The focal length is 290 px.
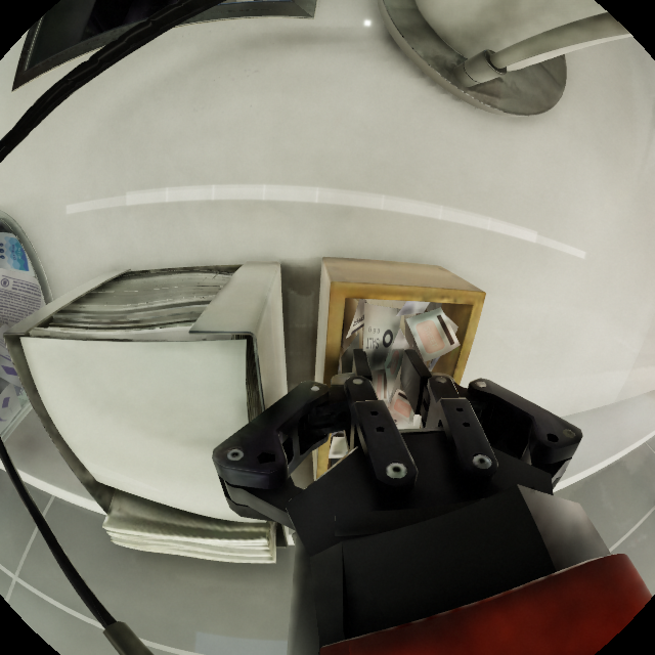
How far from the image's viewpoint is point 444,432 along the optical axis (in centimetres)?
9.4

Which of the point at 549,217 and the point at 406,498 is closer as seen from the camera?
the point at 406,498

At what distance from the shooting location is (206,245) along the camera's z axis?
0.596 feet

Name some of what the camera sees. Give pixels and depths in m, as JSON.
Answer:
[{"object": "salt packet", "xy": [375, 333], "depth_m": 0.156}, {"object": "wooden box", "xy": [457, 302], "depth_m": 0.147}, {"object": "silver paper towel holder", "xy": [500, 96], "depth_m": 0.132}, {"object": "silver napkin holder", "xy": [245, 300], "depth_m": 0.115}]

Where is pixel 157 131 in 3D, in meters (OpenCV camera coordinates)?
(-0.115, -0.133, 0.142)

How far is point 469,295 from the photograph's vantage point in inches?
5.76

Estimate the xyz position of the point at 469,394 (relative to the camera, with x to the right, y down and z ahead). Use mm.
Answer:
(65, 31, 120)

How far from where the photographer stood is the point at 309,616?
3.7 centimetres

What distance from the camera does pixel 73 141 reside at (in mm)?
129

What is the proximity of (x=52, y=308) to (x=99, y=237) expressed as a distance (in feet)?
0.291

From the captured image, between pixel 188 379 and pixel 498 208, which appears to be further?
pixel 498 208

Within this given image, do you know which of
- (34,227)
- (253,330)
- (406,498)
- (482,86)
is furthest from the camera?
(34,227)

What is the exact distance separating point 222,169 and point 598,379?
0.516m

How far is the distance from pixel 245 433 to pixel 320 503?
0.035m

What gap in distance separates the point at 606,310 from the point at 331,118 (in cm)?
36.9

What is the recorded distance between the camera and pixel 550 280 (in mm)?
216

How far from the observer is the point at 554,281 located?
0.217 metres

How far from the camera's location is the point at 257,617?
12.3 centimetres
